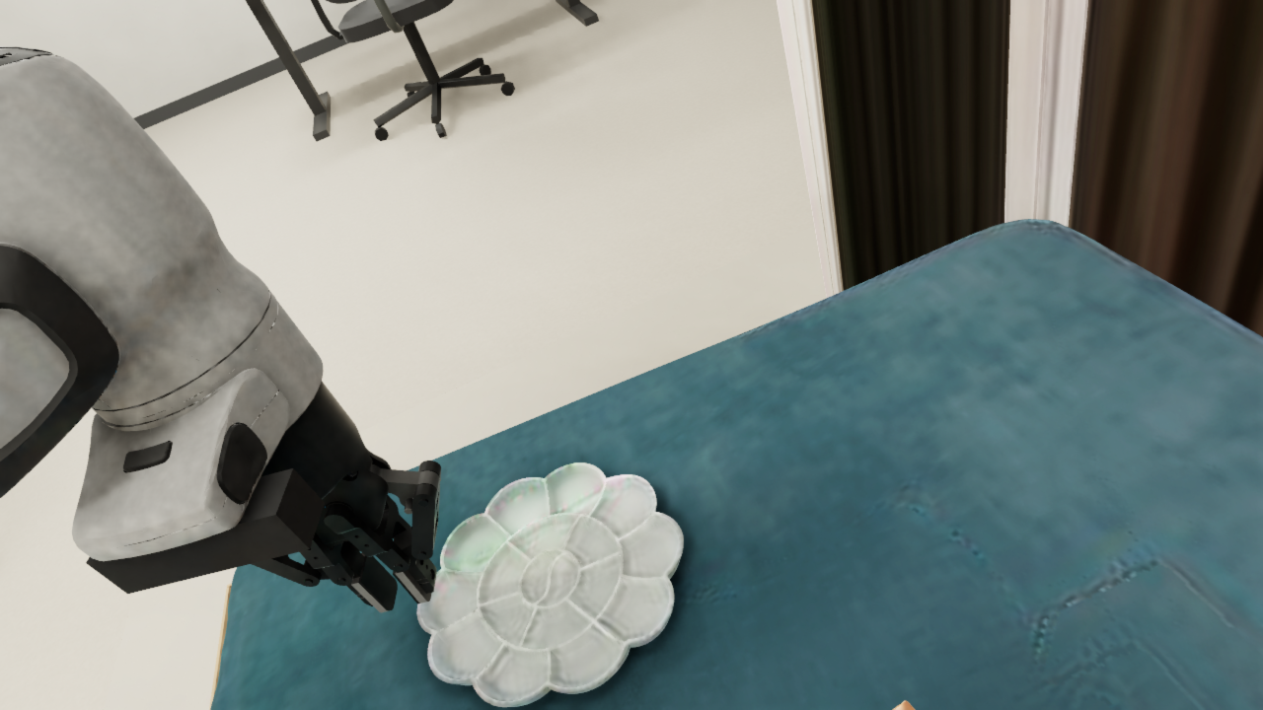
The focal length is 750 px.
| depth of the flower shaped palette | 504 millimeters |
| the flower shaped palette real width | 173 millimeters |
